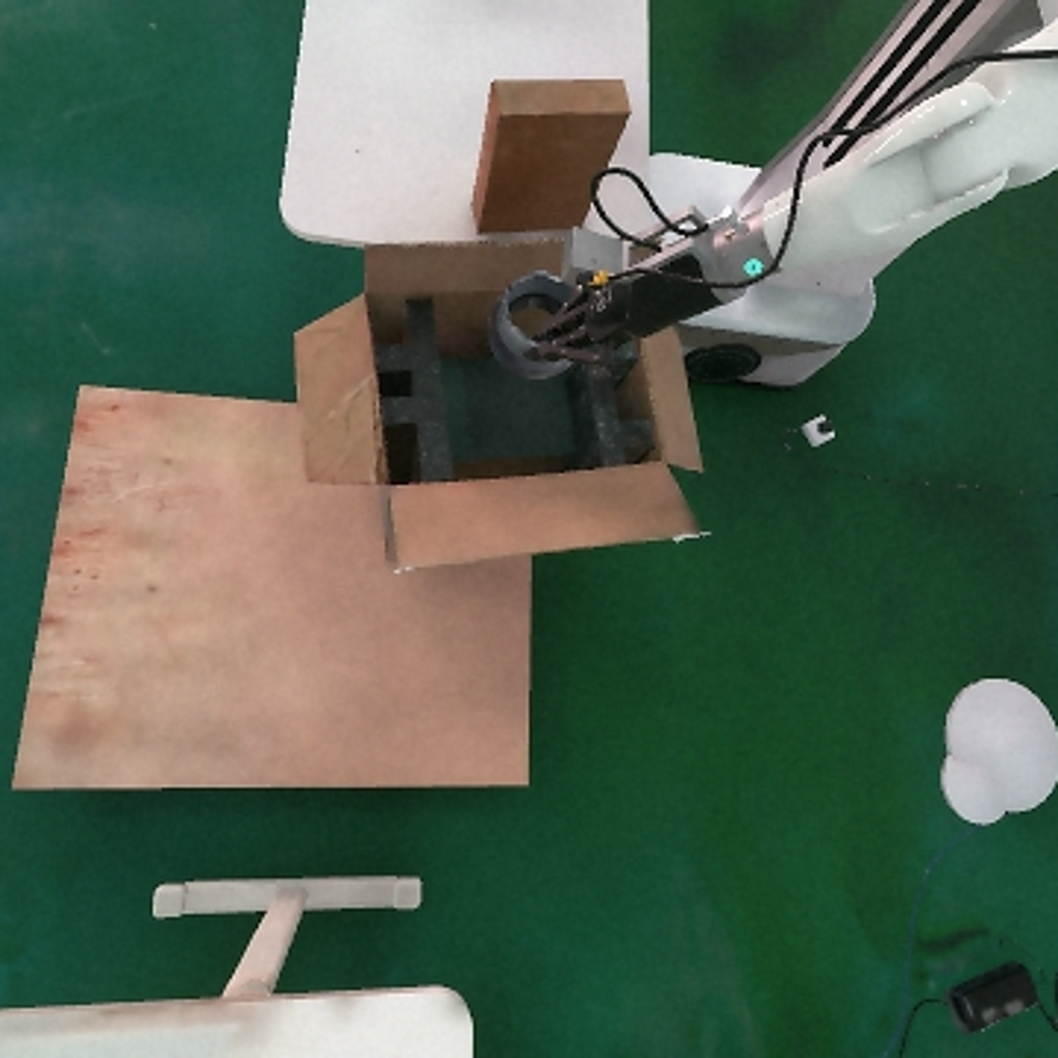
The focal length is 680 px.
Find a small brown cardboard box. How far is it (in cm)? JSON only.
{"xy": [551, 160], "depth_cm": 95.2}
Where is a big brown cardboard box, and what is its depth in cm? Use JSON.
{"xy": [418, 512], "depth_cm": 88.6}
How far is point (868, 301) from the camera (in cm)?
168.0
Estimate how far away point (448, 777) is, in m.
1.410
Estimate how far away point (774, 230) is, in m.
0.571
